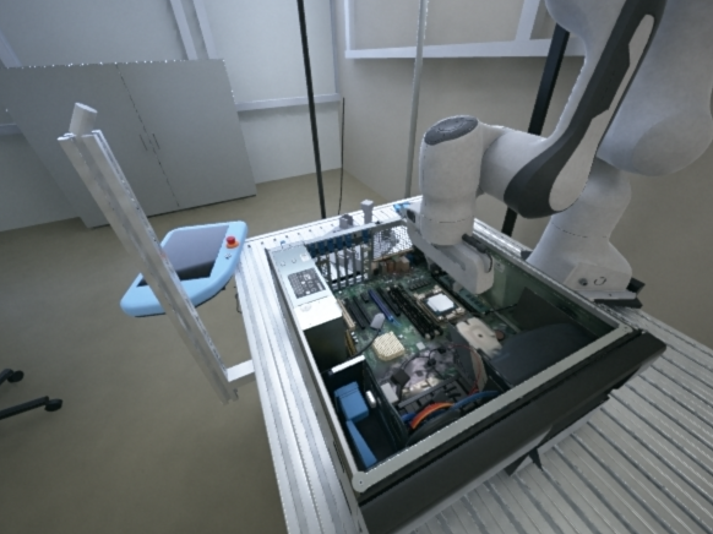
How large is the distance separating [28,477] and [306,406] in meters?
1.484

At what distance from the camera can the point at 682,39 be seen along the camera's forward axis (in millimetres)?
382

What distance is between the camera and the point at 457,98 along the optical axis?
5.932 ft

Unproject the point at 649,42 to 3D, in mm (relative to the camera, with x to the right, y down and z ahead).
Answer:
(318, -244, 299)

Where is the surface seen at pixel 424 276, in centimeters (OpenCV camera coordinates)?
(17.0, 2.1, 70.1)

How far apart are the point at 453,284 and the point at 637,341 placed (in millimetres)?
250

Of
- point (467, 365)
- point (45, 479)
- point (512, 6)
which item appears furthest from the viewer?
point (512, 6)

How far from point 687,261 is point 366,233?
1.338 meters

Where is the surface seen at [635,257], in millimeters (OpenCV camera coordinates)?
(1214, -43, 1230)

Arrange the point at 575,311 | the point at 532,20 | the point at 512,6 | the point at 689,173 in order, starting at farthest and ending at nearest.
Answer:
the point at 512,6 > the point at 532,20 > the point at 689,173 > the point at 575,311

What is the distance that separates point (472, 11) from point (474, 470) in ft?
7.014

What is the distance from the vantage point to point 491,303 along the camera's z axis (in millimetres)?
600

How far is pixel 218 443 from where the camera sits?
1192 millimetres

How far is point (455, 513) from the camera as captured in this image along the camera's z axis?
1.214 ft

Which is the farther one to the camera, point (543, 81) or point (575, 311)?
point (543, 81)

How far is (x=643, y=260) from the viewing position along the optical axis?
1.206 metres

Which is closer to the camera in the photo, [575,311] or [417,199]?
[575,311]

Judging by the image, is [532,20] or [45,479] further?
[532,20]

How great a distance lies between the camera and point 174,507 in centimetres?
103.2

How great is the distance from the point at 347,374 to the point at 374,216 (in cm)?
72.8

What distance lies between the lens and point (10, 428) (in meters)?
1.264

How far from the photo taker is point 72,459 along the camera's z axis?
115.9 cm

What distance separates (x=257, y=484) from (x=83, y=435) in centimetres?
83.2
